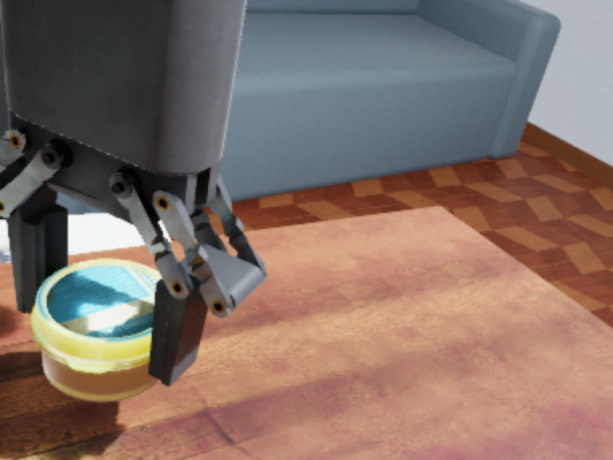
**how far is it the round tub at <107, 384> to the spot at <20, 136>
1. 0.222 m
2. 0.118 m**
2

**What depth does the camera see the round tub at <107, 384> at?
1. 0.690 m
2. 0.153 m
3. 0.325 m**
3

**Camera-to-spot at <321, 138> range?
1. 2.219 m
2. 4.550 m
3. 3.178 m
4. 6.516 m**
1

